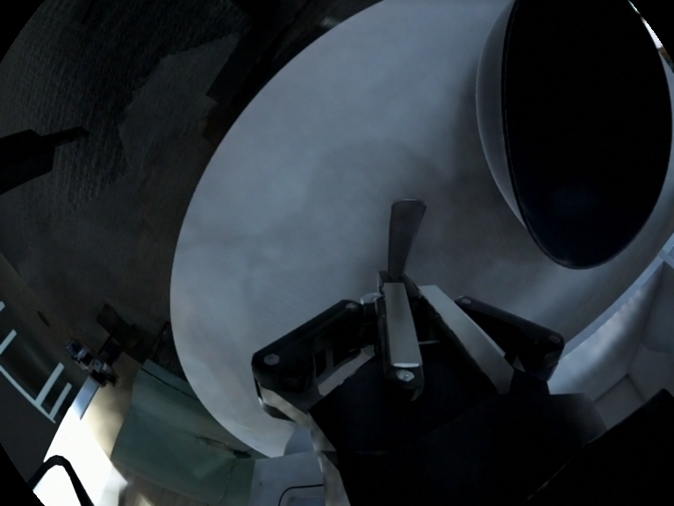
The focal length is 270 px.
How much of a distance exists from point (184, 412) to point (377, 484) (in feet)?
4.77

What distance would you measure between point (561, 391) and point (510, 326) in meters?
0.21

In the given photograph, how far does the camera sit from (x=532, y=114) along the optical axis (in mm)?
128

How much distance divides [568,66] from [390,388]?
0.23m

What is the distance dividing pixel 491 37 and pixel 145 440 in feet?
6.47

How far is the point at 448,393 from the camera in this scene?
67 millimetres

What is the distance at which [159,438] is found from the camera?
3.575 feet

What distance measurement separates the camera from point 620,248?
105mm

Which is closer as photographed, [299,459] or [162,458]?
[299,459]

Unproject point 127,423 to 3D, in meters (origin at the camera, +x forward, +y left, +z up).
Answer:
(1.013, 1.260, -1.028)

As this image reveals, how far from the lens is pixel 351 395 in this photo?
0.234ft

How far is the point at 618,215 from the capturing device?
11.4cm

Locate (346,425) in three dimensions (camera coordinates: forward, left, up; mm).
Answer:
(60, -2, -45)

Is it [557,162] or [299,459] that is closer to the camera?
[557,162]

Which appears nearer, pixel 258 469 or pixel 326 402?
pixel 326 402

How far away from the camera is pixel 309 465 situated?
8.51 inches

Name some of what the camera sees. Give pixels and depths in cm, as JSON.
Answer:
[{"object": "black bowl", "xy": [599, 108], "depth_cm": 11.0}, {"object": "spoon", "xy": [399, 249], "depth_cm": 14.4}]

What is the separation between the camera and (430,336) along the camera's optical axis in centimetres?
10.3
